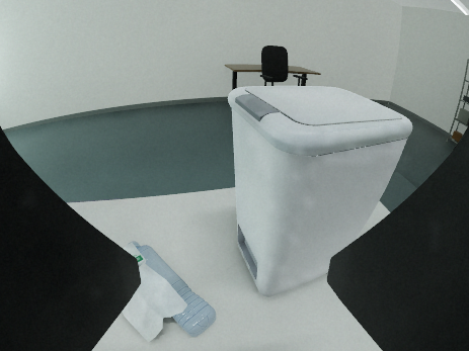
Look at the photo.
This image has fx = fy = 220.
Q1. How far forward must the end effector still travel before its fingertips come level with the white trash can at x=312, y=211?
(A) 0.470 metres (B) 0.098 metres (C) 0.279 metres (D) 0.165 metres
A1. (D) 0.165 metres

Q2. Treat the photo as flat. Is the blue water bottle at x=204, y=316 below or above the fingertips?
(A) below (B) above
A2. (A) below

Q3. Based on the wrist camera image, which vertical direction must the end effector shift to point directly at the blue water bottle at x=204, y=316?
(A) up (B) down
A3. (B) down

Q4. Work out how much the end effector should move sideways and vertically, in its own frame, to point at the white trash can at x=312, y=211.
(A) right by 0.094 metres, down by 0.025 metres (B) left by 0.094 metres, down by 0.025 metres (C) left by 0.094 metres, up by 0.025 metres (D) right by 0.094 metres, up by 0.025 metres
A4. (A) right by 0.094 metres, down by 0.025 metres

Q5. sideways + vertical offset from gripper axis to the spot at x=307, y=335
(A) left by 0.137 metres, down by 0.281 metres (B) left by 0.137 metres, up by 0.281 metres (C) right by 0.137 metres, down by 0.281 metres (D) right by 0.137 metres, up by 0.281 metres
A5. (C) right by 0.137 metres, down by 0.281 metres

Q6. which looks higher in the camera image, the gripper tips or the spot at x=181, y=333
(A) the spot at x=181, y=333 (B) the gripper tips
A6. (B) the gripper tips

